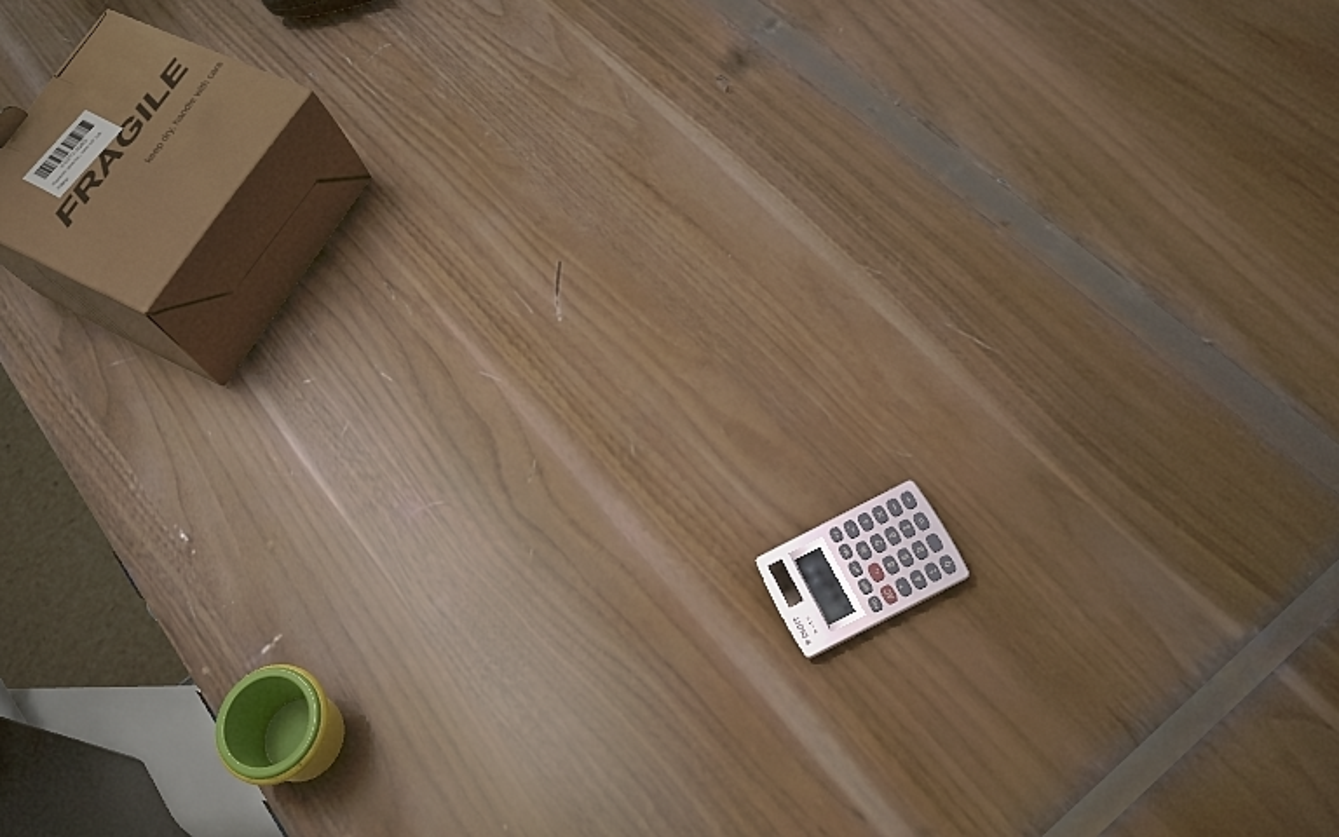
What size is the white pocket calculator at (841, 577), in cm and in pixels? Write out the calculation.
Actual size: about 8.6 cm
Edges: (779, 610), (943, 526)
Size in pixels = sqrt((943 - 779)^2 + (610 - 526)^2) = 184 px
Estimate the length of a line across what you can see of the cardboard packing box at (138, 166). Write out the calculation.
Actual size: about 17.5 cm
Edges: (38, 96), (299, 279)
Size in pixels = sqrt((299 - 38)^2 + (279 - 96)^2) = 319 px
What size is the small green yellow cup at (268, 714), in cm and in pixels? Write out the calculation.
Actual size: about 5.0 cm
Edges: (268, 668), (268, 777)
Size in pixels = 777 - 668 = 109 px
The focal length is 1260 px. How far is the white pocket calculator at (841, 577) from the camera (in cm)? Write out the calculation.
Depth = focal length * actual size / size in pixels = 1260 * 8.6 / 184 = 58.9 cm
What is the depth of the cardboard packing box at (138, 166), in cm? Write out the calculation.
Depth = focal length * actual size / size in pixels = 1260 * 17.5 / 319 = 69.1 cm
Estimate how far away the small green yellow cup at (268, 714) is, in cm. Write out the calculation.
Depth = focal length * actual size / size in pixels = 1260 * 5.0 / 109 = 57.8 cm
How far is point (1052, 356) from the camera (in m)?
0.63
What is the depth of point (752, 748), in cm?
57.5
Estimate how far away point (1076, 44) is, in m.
0.70
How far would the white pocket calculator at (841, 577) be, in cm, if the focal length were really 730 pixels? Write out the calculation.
Depth = focal length * actual size / size in pixels = 730 * 8.6 / 184 = 34.1 cm
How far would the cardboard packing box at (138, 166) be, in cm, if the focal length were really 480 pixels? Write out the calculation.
Depth = focal length * actual size / size in pixels = 480 * 17.5 / 319 = 26.3 cm
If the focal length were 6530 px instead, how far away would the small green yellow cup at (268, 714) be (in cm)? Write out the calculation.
Depth = focal length * actual size / size in pixels = 6530 * 5.0 / 109 = 299.5 cm
